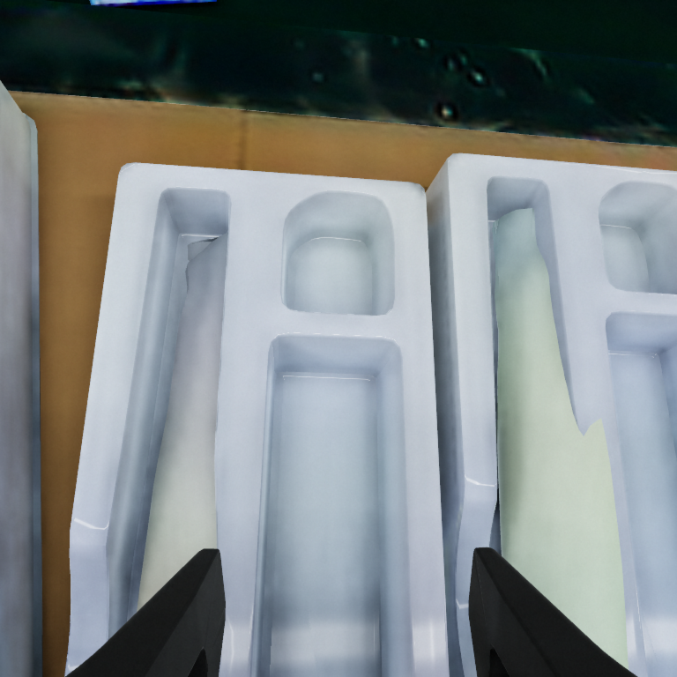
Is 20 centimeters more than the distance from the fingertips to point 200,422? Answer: Yes.
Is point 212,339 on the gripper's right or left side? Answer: Left.
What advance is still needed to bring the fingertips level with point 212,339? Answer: About 10.2 centimeters.
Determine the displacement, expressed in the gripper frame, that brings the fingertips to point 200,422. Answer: Left by 4.2 centimeters / down by 2.1 centimeters / forward by 8.2 centimeters.
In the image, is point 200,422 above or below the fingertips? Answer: Above.
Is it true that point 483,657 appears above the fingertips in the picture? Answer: No.
